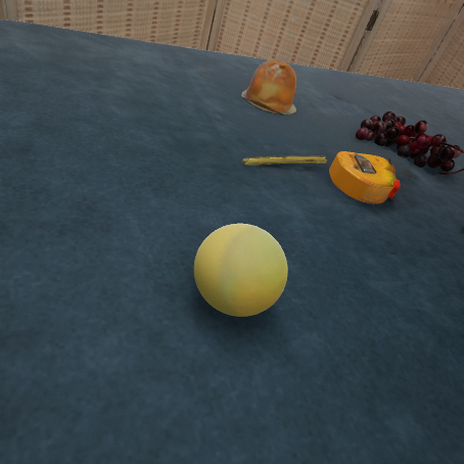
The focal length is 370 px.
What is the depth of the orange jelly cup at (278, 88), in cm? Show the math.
Real size ≈ 6.6 cm
Edge pixels: (254, 74), (293, 98)
Apparent size = sqrt((293 - 254)^2 + (98 - 74)^2) = 46 px
Depth = focal length * real size / apparent size = 370 * 6.6 / 46 = 53.1 cm
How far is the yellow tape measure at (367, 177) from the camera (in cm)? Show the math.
Real size ≈ 7.5 cm
Edge pixels: (329, 170), (399, 184)
Apparent size = sqrt((399 - 329)^2 + (184 - 170)^2) = 71 px
Depth = focal length * real size / apparent size = 370 * 7.5 / 71 = 39.1 cm
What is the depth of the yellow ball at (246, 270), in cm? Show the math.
Real size ≈ 5.8 cm
Edge pixels: (194, 270), (287, 270)
Apparent size = 287 - 194 = 93 px
Depth = focal length * real size / apparent size = 370 * 5.8 / 93 = 23.1 cm
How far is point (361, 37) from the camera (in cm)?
115.1
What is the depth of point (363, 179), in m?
0.39
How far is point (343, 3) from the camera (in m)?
1.08
